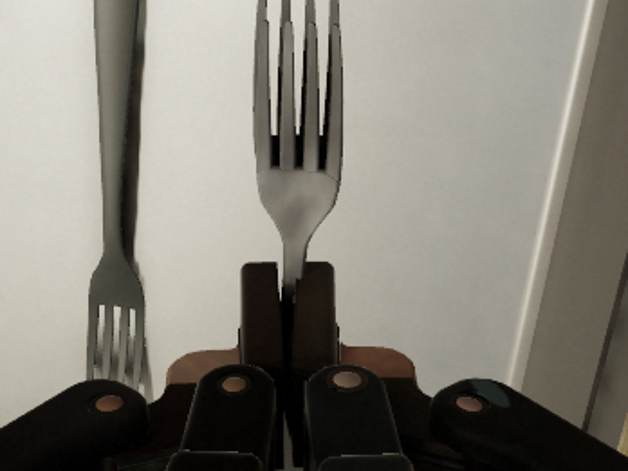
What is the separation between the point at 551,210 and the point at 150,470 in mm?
255

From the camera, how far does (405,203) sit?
39.0cm

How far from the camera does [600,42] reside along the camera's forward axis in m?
0.35

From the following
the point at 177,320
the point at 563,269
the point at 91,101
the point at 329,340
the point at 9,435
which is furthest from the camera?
the point at 177,320

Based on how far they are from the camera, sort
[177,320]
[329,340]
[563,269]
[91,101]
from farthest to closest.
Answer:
[177,320]
[91,101]
[563,269]
[329,340]

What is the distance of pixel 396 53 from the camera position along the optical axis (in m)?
0.37

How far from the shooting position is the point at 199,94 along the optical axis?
380 mm

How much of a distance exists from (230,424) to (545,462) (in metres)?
0.04

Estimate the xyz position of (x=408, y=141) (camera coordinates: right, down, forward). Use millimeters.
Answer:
(32, -32, 380)

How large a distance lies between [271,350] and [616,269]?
14.1cm

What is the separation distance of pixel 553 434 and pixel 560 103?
0.767 ft

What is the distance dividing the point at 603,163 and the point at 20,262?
0.22m

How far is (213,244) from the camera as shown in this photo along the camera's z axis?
405 millimetres

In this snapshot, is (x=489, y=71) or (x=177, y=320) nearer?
(x=489, y=71)

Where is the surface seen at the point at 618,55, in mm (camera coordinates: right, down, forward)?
(87, -52, 321)

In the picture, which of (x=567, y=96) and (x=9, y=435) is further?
(x=567, y=96)

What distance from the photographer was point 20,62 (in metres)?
0.38

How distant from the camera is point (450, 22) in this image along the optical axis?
36.0cm

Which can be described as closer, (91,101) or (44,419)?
(44,419)

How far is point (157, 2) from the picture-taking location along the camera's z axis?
1.203 feet

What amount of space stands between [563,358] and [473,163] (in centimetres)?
7.8

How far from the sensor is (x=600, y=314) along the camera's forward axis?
0.30 metres

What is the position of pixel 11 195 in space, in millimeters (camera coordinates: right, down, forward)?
(-111, -15, 404)
